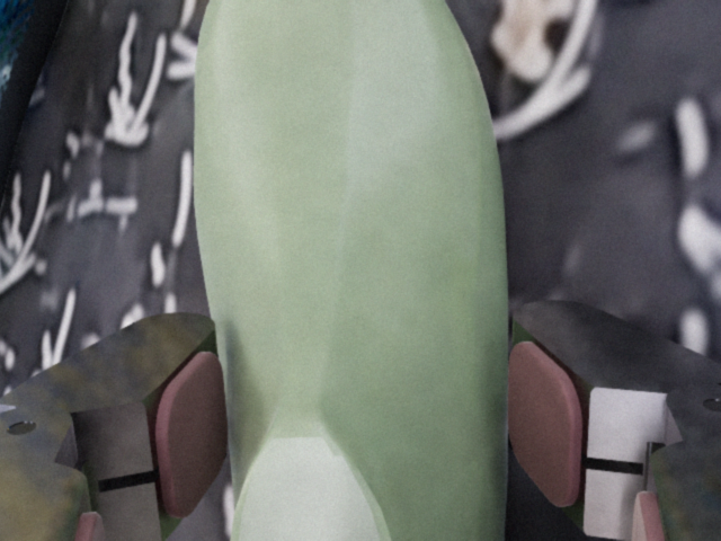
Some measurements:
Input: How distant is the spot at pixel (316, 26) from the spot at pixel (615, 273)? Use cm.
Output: 10.3 cm
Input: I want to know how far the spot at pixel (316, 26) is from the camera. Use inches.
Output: 9.7 in
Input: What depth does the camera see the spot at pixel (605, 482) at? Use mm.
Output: 180 mm
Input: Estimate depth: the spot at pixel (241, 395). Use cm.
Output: 20.0 cm
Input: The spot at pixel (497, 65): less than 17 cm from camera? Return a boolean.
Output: False
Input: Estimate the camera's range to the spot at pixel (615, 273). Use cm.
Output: 23.8 cm
